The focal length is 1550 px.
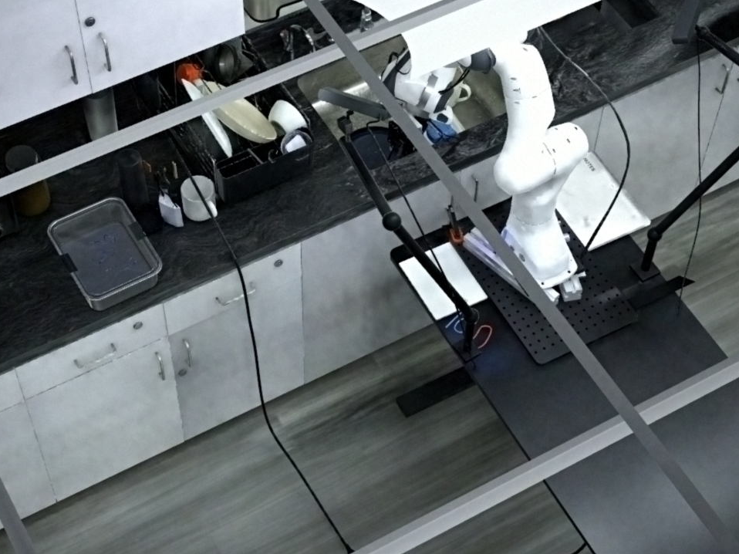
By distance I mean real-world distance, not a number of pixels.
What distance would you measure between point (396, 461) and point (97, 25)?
170.5 cm

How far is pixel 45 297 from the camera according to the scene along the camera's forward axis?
151.08 inches

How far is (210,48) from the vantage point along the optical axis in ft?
13.295

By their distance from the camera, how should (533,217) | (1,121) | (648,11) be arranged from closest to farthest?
(1,121) < (533,217) < (648,11)

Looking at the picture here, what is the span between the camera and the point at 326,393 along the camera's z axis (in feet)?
15.414

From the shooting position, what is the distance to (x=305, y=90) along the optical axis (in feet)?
14.262

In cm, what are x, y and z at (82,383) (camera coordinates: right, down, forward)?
(-73.5, 27.2, 397.9)

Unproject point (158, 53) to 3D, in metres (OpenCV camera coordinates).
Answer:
(-0.495, -0.524, 3.640)

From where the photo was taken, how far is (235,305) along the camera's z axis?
4085 millimetres

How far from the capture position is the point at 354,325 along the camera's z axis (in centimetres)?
448.7

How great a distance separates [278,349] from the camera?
14.330ft

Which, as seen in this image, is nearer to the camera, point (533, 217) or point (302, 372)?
point (533, 217)

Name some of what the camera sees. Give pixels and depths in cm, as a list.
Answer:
- base cabinet door (70, 429): 411.2 cm
- utensil holder (241, 182): 390.7 cm
- clear rectangular container (83, 236): 384.8 cm
- large cream plate (248, 122): 399.7 cm

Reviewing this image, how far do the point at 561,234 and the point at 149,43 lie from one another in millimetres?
1146

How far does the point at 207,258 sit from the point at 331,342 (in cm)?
69.3

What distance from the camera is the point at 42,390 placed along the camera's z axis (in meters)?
3.910

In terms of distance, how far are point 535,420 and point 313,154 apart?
0.882m

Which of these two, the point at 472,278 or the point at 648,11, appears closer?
the point at 472,278
